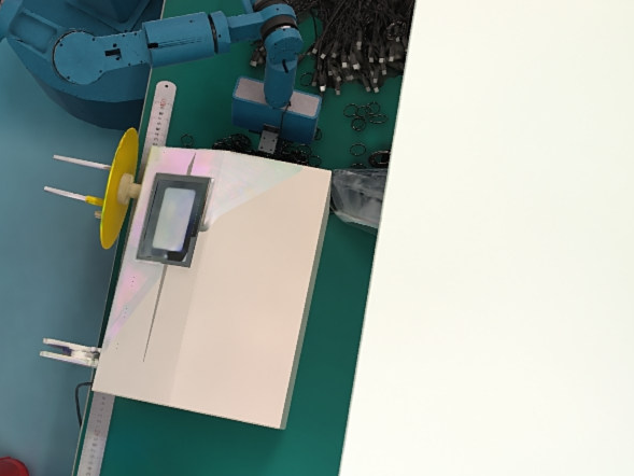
Point (348,8) lies at a distance from the ruler at pixel (98,443) of about 0.89 metres.
Point (303,391) sits deeper in the scene than point (617,72), by 0.53 metres.
Between point (517,161) and the ruler at pixel (98,443), the greater distance from the camera belongs to the ruler at pixel (98,443).
